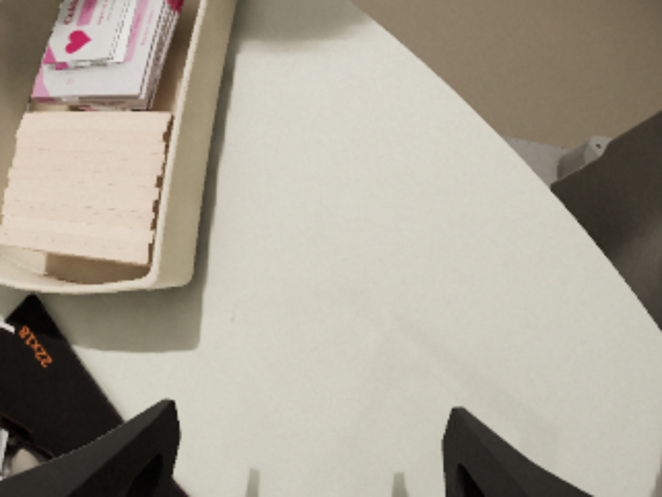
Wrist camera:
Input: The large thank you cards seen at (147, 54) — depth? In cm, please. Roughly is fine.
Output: 20 cm
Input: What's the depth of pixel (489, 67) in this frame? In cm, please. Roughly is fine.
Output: 105 cm
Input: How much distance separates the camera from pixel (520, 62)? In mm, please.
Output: 1058 mm
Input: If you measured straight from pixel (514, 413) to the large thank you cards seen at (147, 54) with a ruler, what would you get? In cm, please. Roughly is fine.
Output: 28 cm
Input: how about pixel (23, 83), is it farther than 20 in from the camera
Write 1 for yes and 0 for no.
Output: 0
